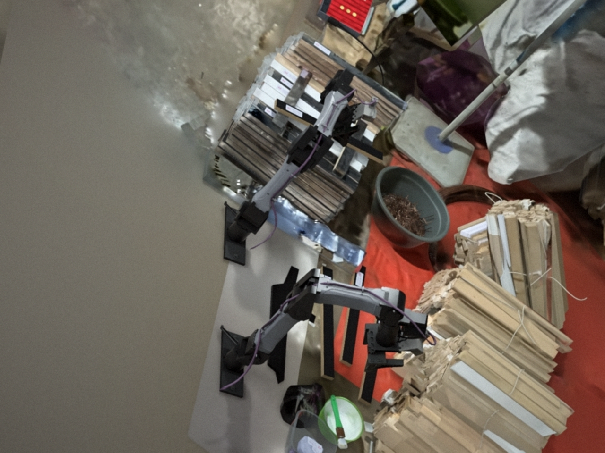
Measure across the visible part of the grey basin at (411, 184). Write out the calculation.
Real size ≈ 30.4 cm
Edge pixels: (398, 166), (418, 245)
Size in the image = sqrt((418 - 398)^2 + (245 - 166)^2) = 81 px
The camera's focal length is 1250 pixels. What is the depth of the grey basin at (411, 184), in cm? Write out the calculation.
Depth = focal length * real size / size in the image = 1250 * 30.4 / 81 = 469.1 cm
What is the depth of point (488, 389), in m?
3.758
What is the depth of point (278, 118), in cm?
402.6
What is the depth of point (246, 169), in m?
4.140
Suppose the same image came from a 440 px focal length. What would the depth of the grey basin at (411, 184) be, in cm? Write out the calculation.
Depth = focal length * real size / size in the image = 440 * 30.4 / 81 = 165.1 cm
